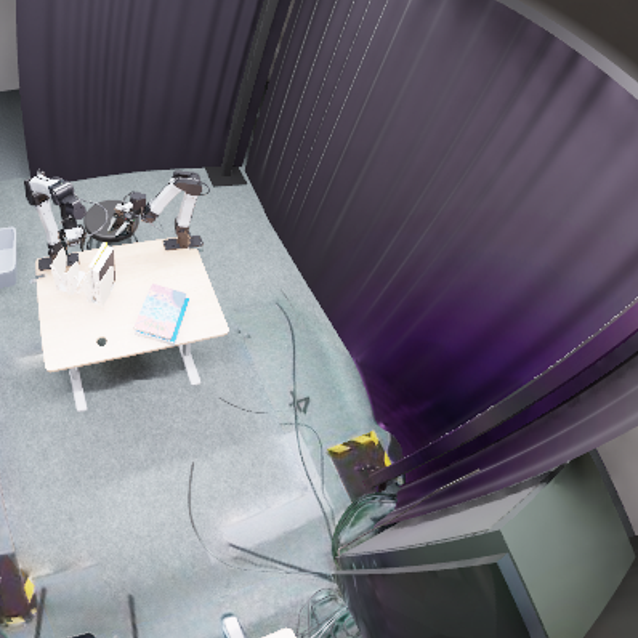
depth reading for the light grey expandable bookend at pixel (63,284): 1.49 m
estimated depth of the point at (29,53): 1.72 m
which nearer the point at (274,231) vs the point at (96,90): the point at (96,90)
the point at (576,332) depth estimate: 1.39 m
